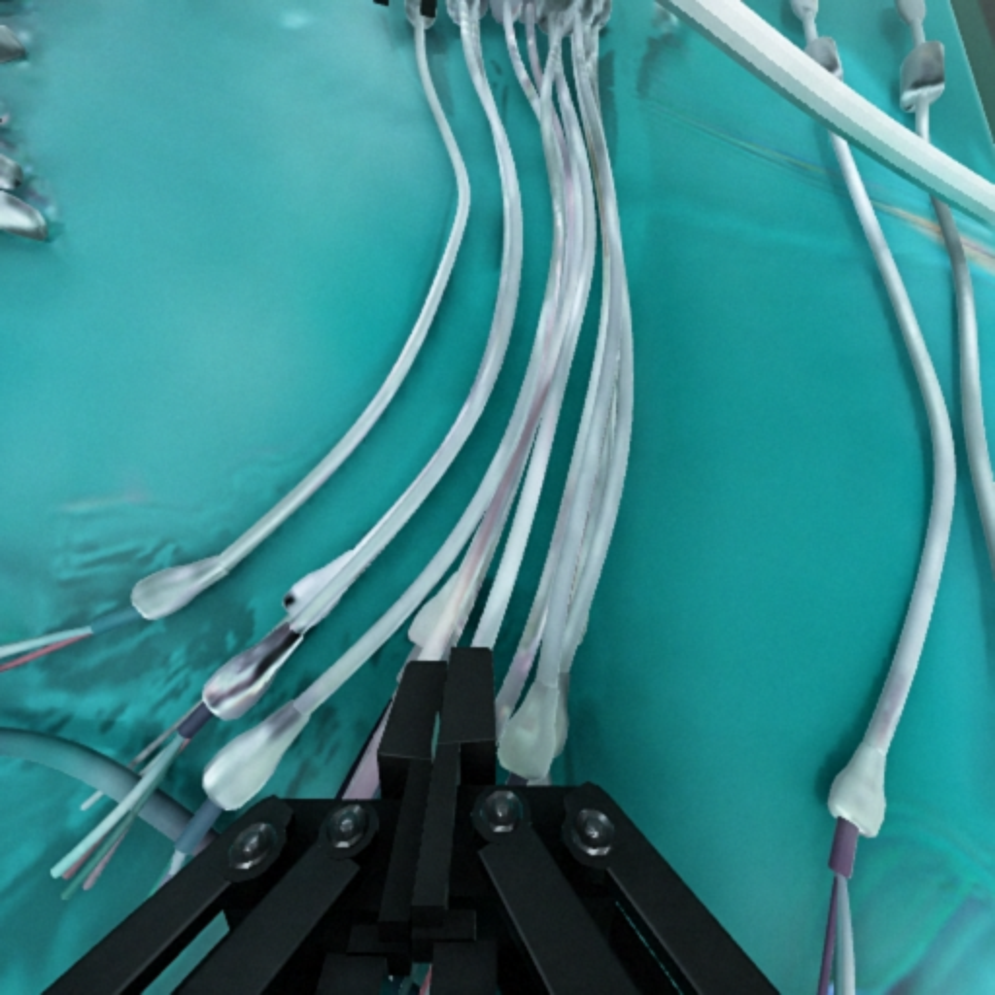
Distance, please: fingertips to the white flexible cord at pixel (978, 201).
The fingertips are 22.0 cm from the white flexible cord at pixel (978, 201).
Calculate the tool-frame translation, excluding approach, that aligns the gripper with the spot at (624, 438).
To line the gripper up with the spot at (624, 438) in its own frame, it should move 4.7 cm to the right and 3.1 cm up.
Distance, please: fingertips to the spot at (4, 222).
The fingertips are 22.6 cm from the spot at (4, 222).
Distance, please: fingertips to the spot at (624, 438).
The fingertips are 8.3 cm from the spot at (624, 438).
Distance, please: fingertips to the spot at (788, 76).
The fingertips are 17.8 cm from the spot at (788, 76).
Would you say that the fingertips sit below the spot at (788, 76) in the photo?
Yes.
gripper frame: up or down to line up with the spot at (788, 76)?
To aim directly at the spot at (788, 76), the end effector must shift, in its own frame, up.
